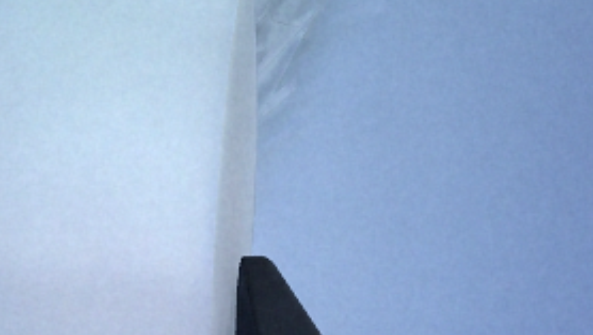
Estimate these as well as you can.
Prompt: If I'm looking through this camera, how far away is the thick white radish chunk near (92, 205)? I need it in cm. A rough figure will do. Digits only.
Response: 8

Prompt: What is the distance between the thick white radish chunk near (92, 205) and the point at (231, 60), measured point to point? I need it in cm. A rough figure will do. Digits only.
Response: 2

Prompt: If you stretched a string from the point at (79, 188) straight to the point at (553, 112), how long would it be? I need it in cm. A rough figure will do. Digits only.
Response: 16

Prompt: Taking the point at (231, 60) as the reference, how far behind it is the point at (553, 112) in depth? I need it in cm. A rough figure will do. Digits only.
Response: 13

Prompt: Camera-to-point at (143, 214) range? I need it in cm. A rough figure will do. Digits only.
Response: 8

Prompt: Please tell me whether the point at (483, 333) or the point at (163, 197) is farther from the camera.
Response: point at (483, 333)

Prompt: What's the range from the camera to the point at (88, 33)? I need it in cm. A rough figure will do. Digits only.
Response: 9

